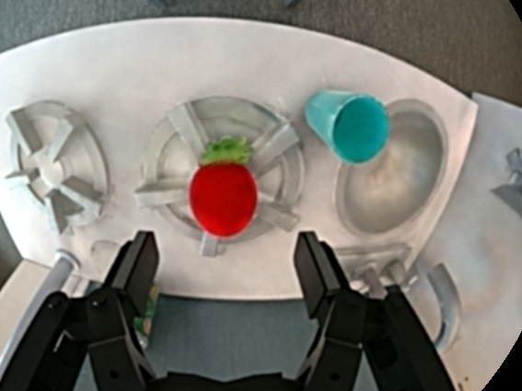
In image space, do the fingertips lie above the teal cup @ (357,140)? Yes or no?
No.
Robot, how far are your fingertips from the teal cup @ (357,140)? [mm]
The fingertips are 107 millimeters from the teal cup @ (357,140).
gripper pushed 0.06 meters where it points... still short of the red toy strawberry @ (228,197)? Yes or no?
No
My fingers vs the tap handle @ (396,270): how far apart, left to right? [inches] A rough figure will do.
8 inches right or so.
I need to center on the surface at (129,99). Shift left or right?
The surface at (129,99)? left.
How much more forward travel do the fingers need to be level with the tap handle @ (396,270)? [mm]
About 63 millimeters.
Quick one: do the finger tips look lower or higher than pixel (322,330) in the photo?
The finger tips are higher in the photo.
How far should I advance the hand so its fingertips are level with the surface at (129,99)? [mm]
82 millimeters in the pointing direction.
